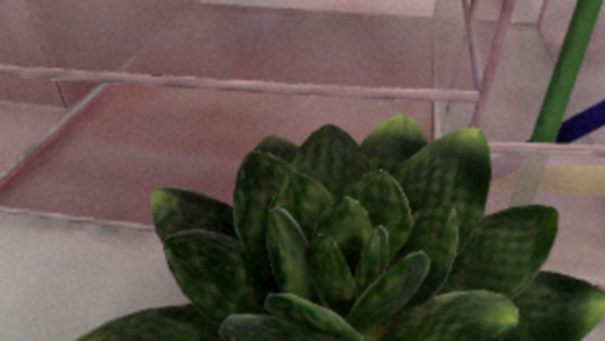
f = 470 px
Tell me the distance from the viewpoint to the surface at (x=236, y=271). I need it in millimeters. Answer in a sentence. The range from the camera to the surface at (x=236, y=271) is 71 mm.
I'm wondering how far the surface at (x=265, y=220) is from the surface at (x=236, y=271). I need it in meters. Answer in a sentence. The Euclidean distance from the surface at (x=236, y=271) to the surface at (x=265, y=220) measures 0.010 m.
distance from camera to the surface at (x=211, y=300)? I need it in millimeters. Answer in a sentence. The surface at (x=211, y=300) sits 65 mm from the camera.
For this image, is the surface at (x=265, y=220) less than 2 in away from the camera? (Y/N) N
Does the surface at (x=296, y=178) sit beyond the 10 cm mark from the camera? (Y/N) N
